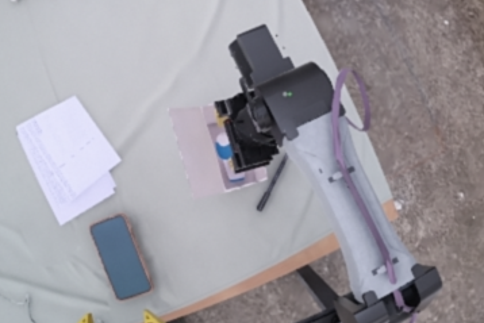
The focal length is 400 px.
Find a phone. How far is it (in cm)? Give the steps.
Pixel: (122, 275)
Endpoints: (105, 217), (136, 297)
Size in the image = sqrt((136 - 105)^2 + (297 - 217)^2) = 86 px
True size: about 16.4 cm
Distance = focal length * true size / size in the image = 400 * 16.4 / 86 = 76.3 cm
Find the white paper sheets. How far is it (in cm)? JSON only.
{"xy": [75, 146], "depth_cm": 78.2}
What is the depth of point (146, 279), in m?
0.711
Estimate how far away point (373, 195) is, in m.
0.343
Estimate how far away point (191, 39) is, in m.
0.798
